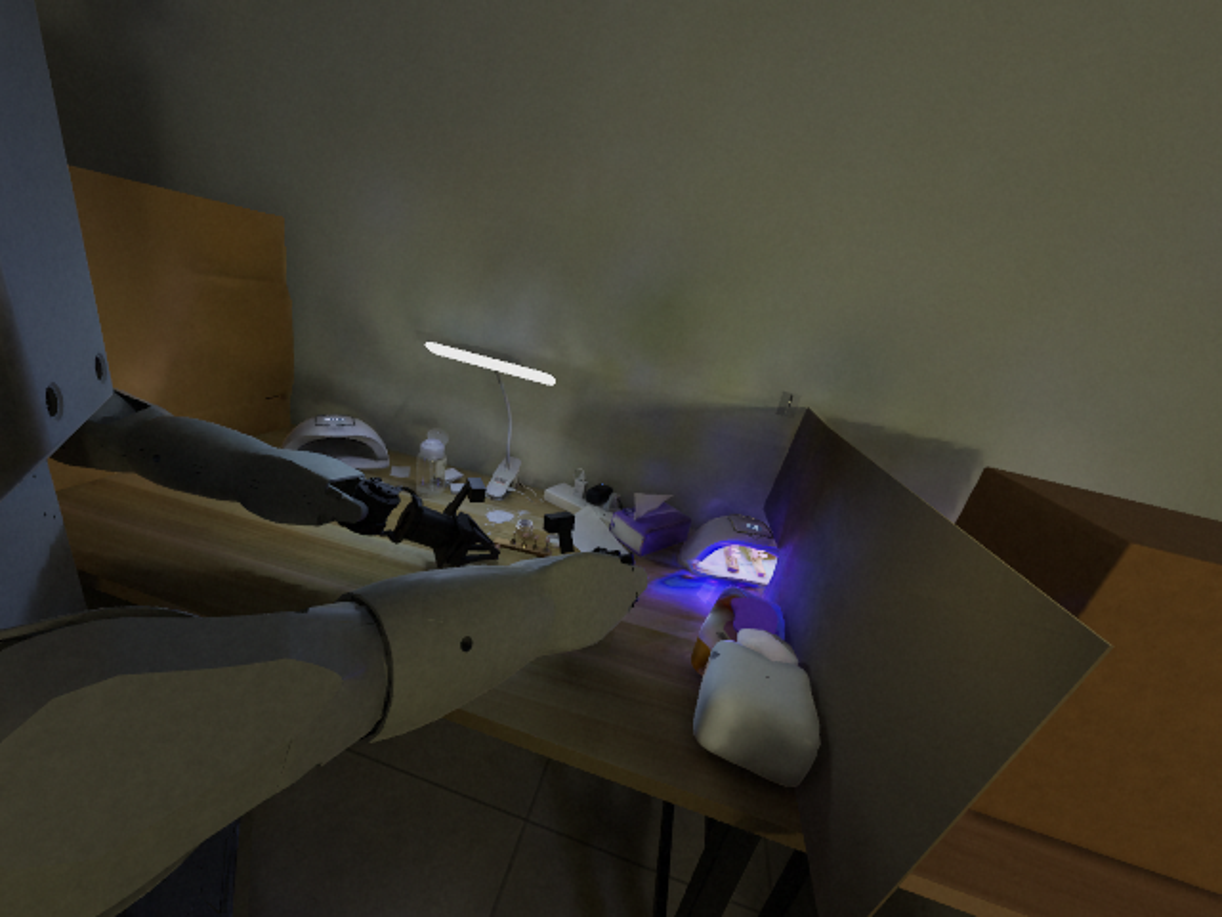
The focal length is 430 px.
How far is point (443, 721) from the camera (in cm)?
124.6
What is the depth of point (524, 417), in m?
1.050
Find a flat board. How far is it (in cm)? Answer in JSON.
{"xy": [963, 625], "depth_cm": 33.4}
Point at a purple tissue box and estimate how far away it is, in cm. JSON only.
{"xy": [652, 532], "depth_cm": 87.0}
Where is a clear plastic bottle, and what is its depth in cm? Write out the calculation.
Location: (432, 467)
Edges: (429, 496), (434, 428)
Span in the image = sqrt((434 - 429)**2 + (496 - 428)**2) = 68 px
True span ~ 15.7 cm
Distance from the camera = focal length * true span / span in the image = 430 * 15.7 / 68 = 99.3 cm
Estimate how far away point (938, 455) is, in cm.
91.1
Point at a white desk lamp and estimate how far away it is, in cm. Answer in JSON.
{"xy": [508, 478], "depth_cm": 100.7}
